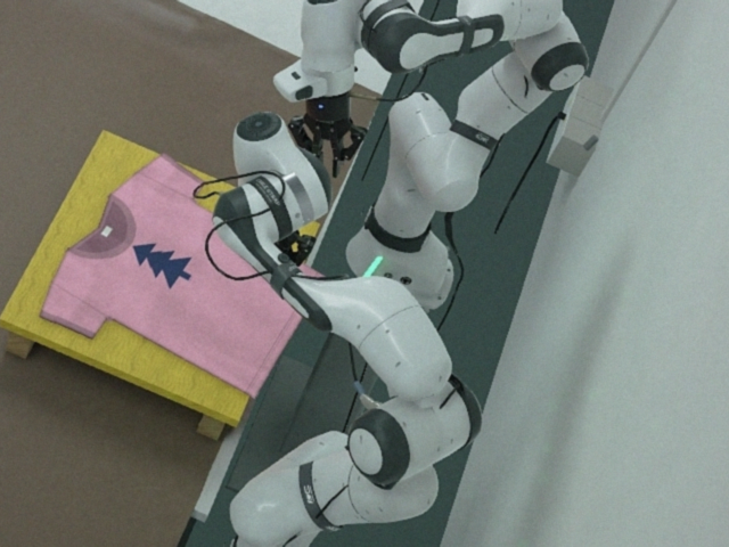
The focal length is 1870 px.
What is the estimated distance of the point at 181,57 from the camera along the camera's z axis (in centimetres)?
380.2

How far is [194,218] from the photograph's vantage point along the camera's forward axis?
3405 millimetres

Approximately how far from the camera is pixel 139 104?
12.098 feet

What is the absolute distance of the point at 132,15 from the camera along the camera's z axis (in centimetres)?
383.3

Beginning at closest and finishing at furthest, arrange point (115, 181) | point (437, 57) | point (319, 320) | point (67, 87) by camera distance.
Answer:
1. point (319, 320)
2. point (437, 57)
3. point (115, 181)
4. point (67, 87)

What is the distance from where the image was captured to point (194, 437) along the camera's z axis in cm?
324.6

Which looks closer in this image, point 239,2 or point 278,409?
point 239,2

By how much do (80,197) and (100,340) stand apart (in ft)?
1.023

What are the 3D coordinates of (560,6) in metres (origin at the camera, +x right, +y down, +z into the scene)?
(0.338, -0.459, 3.227)

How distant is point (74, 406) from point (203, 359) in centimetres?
23.4

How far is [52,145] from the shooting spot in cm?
355.3

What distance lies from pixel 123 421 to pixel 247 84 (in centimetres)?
88.7

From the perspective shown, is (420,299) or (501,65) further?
(420,299)

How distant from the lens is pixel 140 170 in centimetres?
343.5

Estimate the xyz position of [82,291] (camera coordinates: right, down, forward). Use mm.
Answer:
(-486, 30, 3225)

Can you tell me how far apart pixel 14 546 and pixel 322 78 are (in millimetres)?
906

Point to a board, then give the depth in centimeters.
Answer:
(128,348), 318.7 centimeters

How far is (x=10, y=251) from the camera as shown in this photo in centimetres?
336.9
